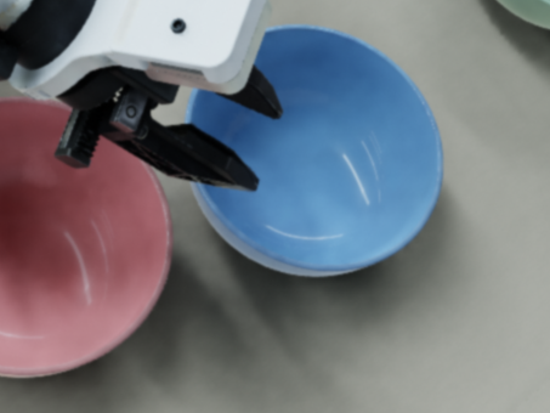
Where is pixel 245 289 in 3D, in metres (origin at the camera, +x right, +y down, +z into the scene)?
(-0.015, 0.042, 0.690)

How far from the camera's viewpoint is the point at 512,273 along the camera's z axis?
2.409ft

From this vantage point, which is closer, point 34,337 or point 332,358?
point 34,337

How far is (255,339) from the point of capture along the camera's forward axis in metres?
0.68

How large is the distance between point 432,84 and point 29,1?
0.33m

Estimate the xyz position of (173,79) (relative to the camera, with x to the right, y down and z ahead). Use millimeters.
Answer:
(-38, -47, 500)

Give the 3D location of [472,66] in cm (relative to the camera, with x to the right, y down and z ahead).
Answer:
(11.5, -8.1, 77.9)

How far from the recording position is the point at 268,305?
690mm

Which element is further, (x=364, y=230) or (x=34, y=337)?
(x=364, y=230)

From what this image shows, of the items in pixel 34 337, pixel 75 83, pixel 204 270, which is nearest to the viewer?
pixel 75 83

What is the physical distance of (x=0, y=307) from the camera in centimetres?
64.9

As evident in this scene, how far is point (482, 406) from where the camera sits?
700 mm

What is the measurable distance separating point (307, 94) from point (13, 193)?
16.5cm

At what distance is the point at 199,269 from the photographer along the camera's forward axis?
2.256 feet

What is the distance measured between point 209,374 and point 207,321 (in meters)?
0.03

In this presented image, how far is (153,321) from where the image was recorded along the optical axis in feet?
2.20

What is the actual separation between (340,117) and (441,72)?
0.08 m

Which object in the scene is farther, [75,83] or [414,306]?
[414,306]

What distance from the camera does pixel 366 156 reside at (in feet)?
2.37

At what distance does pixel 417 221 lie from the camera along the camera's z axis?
2.194 ft

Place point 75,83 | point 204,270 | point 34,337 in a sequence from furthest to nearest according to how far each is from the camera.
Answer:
1. point 204,270
2. point 34,337
3. point 75,83

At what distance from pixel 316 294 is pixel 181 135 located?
0.565 ft
